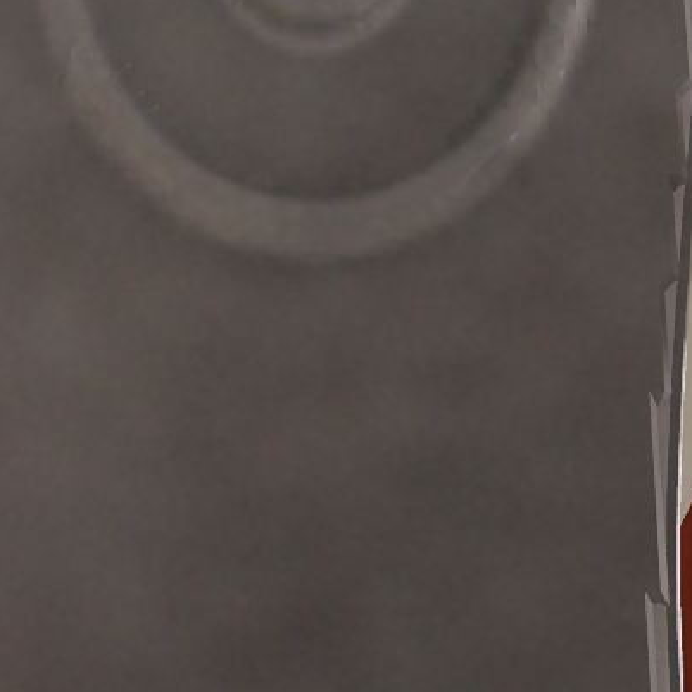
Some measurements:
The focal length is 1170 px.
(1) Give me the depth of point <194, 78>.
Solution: approx. 0.089 metres
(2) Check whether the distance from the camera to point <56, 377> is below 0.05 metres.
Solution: no
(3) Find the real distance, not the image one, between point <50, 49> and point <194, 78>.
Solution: approx. 0.011 metres
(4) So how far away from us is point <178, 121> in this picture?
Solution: approx. 0.088 metres
